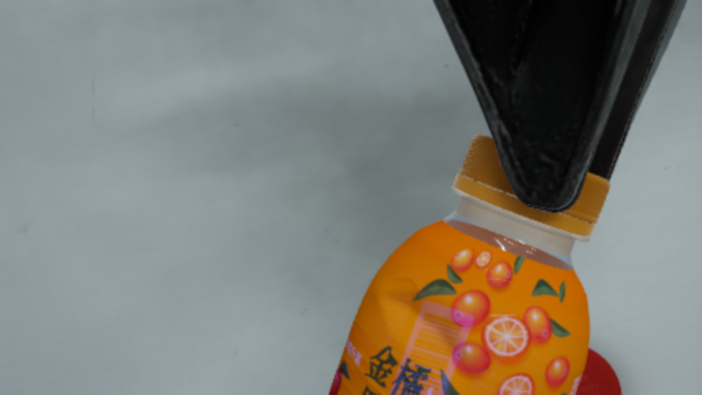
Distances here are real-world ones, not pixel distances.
Measure point 254,50 to point 653,117, straight line. Answer: 195 millimeters
Say the depth of point 206,272. Answer: 360 millimeters
If I'm looking through this camera, how far away is point 634,111? Answer: 232 millimeters
How far into the scene is point 43,168, counting from the camera? Answer: 386 millimeters
